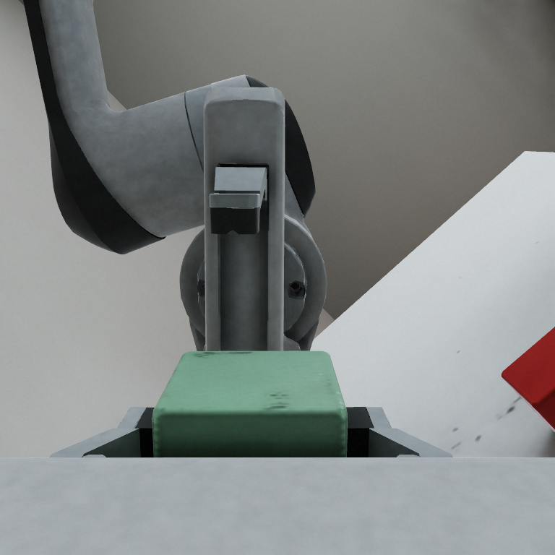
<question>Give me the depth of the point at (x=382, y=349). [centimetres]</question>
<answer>Approximately 63.5 centimetres.</answer>
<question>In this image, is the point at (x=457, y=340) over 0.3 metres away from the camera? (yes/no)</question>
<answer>Yes.</answer>
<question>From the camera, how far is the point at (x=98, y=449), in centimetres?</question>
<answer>Approximately 13.8 centimetres.</answer>
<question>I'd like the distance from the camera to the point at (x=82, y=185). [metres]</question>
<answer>Approximately 0.365 metres.</answer>
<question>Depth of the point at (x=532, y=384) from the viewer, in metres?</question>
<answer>Approximately 0.291 metres.</answer>
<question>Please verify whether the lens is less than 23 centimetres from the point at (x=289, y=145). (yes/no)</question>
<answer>No.</answer>
